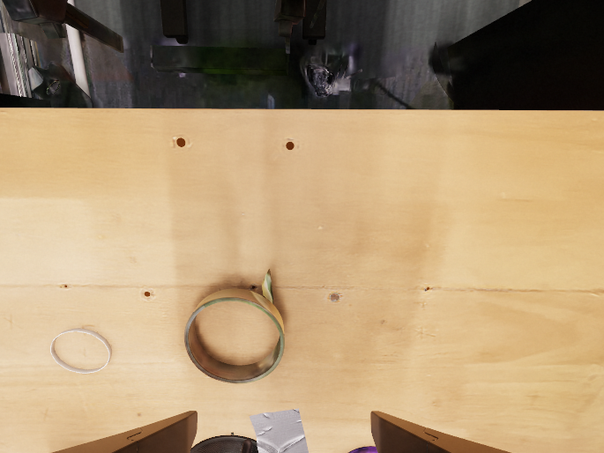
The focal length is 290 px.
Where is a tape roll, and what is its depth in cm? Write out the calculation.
Location: (234, 294)
Edge pixels: (188, 356), (281, 317)
Size in pixels = √((281 − 188)² + (356 − 317)²) = 101 px
Actual size ≈ 8.3 cm
Depth = focal length × actual size / size in pixels = 290 × 8.3 / 101 = 23.8 cm
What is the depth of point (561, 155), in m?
0.216
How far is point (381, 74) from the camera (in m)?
0.989
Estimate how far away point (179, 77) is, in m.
0.996
